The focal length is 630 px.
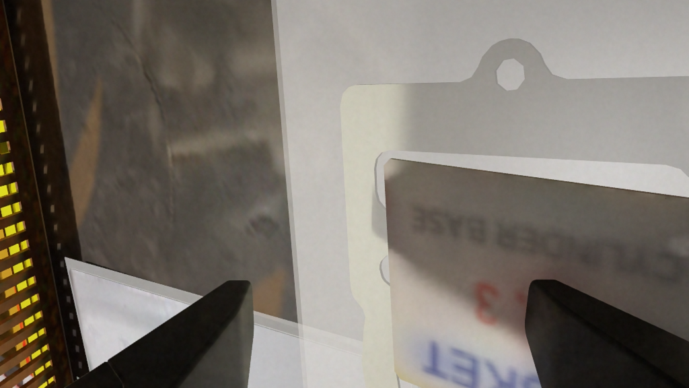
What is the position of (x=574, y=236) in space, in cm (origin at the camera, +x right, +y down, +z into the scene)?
(3.8, 0.7, 10.4)

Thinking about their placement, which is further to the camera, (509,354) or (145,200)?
(145,200)

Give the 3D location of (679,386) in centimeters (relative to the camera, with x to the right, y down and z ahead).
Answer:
(3.6, 2.1, 6.8)

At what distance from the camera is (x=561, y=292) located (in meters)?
0.099

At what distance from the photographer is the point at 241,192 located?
164 millimetres

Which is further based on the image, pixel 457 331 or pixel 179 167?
pixel 179 167

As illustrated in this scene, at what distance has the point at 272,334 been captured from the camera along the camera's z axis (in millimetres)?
166

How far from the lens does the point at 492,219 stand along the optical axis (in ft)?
0.369

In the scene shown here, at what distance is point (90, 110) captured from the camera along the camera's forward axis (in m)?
0.203

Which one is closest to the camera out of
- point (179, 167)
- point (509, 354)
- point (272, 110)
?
point (509, 354)

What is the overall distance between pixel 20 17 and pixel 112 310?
106 mm

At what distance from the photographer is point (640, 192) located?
9.5cm

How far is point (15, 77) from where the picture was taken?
0.225m

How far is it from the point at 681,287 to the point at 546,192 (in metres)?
0.025

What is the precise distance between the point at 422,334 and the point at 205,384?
6.1 centimetres

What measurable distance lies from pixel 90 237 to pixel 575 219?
7.12 inches

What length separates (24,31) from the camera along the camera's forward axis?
218 mm
